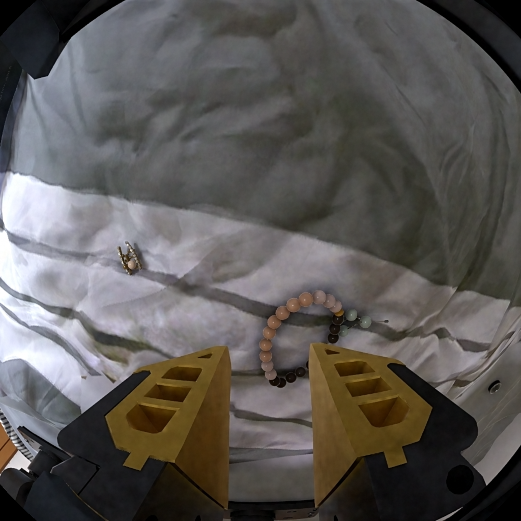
gap fingertips the small hair clip	107 mm
pixel (136, 255) left/right of gripper	Left
fingers to pixel (291, 308) forward along the tool axis	41 mm
pixel (136, 255) depth along approach from the fingertips	67 mm
end effector lateral offset to pixel (278, 321)	6 mm to the right
pixel (291, 308) left/right of gripper	Right
fingers-to-pixel (136, 255) vertical offset, tool frame	15 mm up
fingers to pixel (278, 321) forward along the tool axis	43 mm
